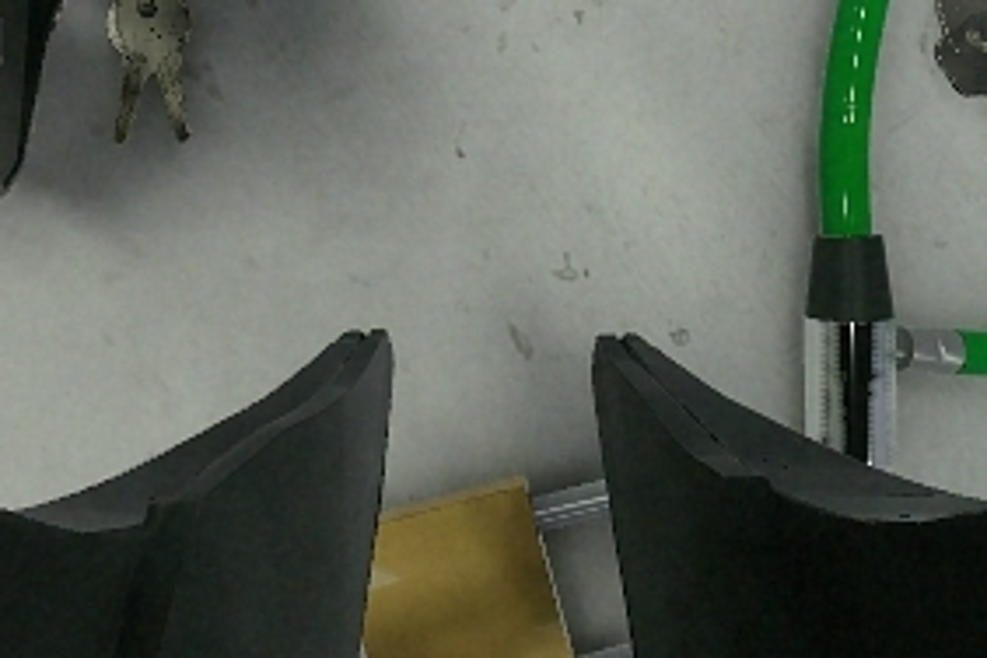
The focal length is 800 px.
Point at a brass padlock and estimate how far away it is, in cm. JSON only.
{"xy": [428, 617], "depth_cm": 21.3}
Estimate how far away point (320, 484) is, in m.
0.093
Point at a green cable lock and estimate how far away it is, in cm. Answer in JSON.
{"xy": [841, 393], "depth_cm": 20.7}
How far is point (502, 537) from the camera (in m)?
0.214
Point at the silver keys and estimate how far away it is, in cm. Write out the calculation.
Pixel: (141, 40)
Opposite edges: (108, 8), (184, 8)
Apparent size = 184 - 108 = 76 px
Physical size ≈ 2.1 cm
Distance from the camera = focal length * physical size / apparent size = 800 * 2.1 / 76 = 22.1 cm
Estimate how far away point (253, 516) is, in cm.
7.2
